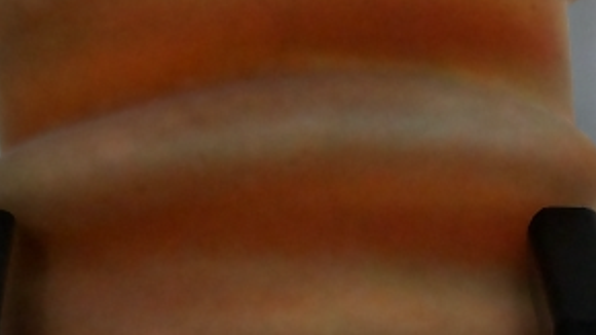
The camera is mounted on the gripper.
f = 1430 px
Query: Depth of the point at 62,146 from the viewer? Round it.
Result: Around 13 cm.
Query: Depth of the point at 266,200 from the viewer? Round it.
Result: Around 13 cm.
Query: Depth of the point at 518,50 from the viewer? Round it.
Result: Around 14 cm.
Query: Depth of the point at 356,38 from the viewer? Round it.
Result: Around 13 cm.
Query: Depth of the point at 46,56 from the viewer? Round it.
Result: Around 14 cm.
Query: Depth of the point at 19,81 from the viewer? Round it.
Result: Around 14 cm.
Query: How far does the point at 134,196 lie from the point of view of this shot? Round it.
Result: It's 13 cm away.
